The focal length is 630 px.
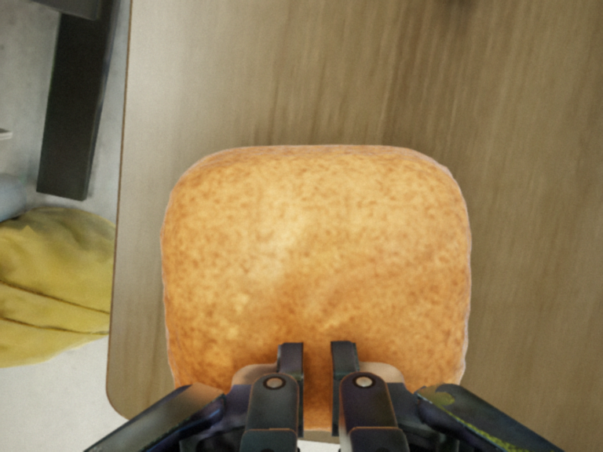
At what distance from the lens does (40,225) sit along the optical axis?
0.903 m

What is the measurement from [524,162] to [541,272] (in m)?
0.049

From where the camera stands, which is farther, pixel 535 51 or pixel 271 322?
pixel 535 51

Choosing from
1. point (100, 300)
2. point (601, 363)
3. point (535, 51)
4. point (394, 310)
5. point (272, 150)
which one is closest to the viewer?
point (394, 310)

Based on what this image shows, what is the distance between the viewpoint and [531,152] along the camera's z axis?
0.260 m

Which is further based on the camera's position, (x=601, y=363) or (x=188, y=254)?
(x=601, y=363)

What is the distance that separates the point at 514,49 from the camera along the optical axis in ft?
0.823

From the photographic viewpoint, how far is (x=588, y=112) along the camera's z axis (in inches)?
10.10

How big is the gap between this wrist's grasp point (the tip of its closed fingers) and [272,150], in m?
0.063

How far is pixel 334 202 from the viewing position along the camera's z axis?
0.593 ft

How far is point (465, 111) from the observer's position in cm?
25.6

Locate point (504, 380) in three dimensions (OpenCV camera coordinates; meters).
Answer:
(0.092, 0.070, 0.283)

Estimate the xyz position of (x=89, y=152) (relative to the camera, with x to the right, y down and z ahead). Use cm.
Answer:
(-31.5, -10.9, 92.8)

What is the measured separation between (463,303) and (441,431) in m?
0.051

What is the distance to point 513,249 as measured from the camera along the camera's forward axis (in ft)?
0.883

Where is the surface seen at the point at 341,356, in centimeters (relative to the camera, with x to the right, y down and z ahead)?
(1.1, 3.6, 17.2)

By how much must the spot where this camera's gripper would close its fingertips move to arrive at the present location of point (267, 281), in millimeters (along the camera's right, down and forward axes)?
(-14, -21, -24)

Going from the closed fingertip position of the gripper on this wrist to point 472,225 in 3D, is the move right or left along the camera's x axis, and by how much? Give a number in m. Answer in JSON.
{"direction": "right", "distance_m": 0.068}

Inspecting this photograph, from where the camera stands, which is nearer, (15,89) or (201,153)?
(201,153)

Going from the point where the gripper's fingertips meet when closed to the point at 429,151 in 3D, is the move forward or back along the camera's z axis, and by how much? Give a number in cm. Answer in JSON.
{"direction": "forward", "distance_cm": 5.7}

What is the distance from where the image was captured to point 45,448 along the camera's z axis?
3.513 ft

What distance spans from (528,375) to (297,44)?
0.580 feet

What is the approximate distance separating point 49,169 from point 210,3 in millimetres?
770

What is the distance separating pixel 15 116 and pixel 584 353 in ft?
2.931

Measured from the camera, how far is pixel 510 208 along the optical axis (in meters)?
0.265

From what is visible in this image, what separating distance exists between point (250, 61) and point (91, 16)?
0.655m

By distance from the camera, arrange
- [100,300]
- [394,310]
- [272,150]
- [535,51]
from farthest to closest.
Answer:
[100,300]
[535,51]
[272,150]
[394,310]
